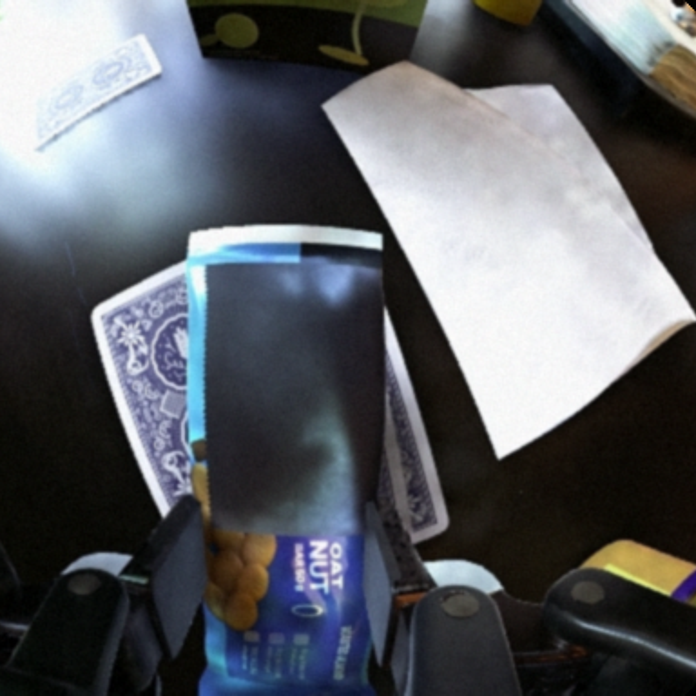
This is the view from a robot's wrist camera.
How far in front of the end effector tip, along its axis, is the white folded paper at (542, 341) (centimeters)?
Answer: 4.3
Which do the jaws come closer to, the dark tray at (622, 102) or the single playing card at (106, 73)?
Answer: single playing card
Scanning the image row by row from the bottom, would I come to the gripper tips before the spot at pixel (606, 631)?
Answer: no
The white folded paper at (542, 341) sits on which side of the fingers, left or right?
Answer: right
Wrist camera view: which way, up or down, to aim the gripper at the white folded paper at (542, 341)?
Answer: up
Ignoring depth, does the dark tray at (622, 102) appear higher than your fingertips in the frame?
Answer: yes
